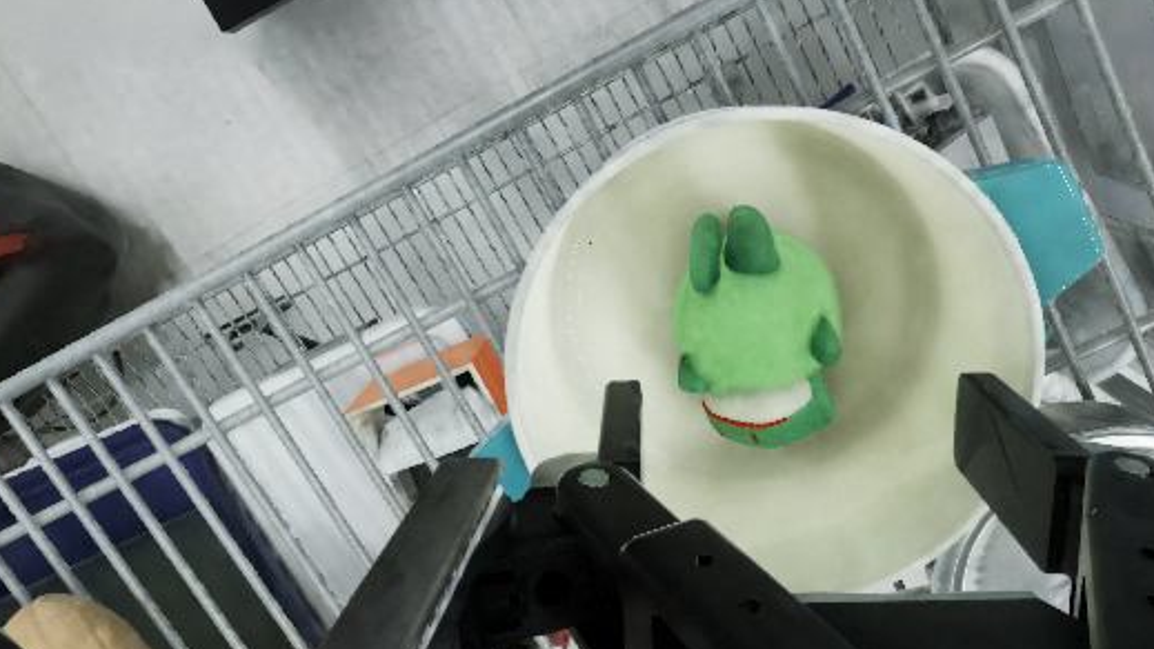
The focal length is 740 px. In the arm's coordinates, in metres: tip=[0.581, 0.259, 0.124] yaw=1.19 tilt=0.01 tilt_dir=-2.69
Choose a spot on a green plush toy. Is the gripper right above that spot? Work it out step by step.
Green plush toy: pixel (772, 301)
Where the gripper would land: (770, 359)
Error right in the image ~ 0.000 m
Error up in the image ~ 0.015 m
Image right, in the arm's axes = (cos(yaw), sin(yaw)) = (cos(1.19), sin(1.19)) = (0.372, 0.928)
Image up, in the arm's axes = (-sin(yaw), cos(yaw)) = (-0.928, 0.372)
Move = error right * image right + error up * image up = 0.000 * (0.372, 0.928) + 0.015 * (-0.928, 0.372) = (-0.014, 0.006) m
Target = tip + move = (0.581, 0.259) + (-0.014, 0.006) = (0.567, 0.265) m
Distance to move = sqrt((-0.014)**2 + 0.006**2) = 0.015 m
Lined up (within 0.02 m)? 0.015 < 0.02, so yes
